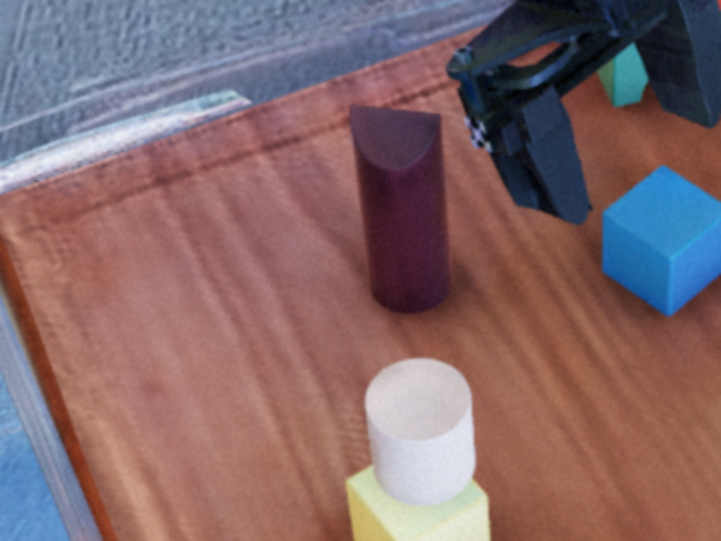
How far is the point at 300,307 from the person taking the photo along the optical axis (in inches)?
27.05

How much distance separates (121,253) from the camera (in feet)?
2.325

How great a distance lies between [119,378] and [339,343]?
0.228 ft

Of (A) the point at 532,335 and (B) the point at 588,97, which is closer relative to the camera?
(A) the point at 532,335

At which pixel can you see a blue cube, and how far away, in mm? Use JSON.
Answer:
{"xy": [655, 224], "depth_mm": 659}

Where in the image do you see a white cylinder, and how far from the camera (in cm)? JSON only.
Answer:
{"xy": [400, 413], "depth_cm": 57.9}

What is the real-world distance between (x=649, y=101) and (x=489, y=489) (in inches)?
6.80

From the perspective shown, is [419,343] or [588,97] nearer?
[419,343]

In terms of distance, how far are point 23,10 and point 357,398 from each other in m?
0.290

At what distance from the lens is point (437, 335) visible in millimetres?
675

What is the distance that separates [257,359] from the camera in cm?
67.4

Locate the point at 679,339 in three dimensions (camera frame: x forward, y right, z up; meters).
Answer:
(0.666, 0.100, -0.022)

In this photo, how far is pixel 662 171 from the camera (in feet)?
2.210

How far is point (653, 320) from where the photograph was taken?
0.672 meters

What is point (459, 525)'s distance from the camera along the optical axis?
0.596 m

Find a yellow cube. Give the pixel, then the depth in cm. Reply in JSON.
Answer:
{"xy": [426, 540], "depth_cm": 59.0}

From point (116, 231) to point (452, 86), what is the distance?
0.130 metres

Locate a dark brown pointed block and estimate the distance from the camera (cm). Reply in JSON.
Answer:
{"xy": [417, 266], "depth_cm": 66.3}

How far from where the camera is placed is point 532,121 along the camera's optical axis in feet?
2.002

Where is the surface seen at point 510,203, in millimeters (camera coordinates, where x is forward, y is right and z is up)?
(710, 50, 22)
